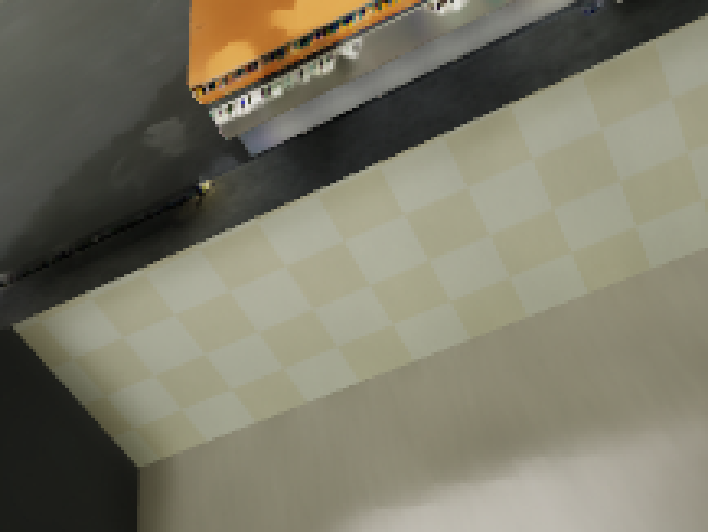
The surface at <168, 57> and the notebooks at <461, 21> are 28.7 centimeters apart.
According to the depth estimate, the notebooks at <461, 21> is 50.8 centimeters from the camera.
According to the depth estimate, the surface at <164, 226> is 57.2 centimeters from the camera.
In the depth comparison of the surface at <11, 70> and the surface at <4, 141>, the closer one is the surface at <4, 141>.
